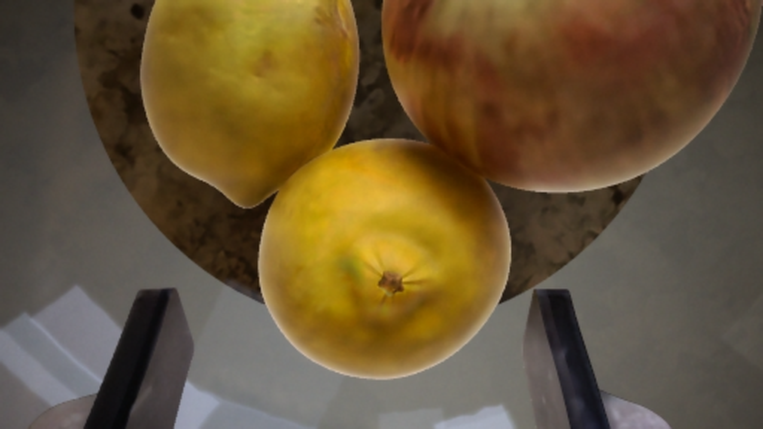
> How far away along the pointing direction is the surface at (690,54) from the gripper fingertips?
6 mm
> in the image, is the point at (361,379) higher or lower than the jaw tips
lower
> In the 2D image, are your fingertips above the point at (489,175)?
no
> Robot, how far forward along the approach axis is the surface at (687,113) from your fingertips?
7 mm
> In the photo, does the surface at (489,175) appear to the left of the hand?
no
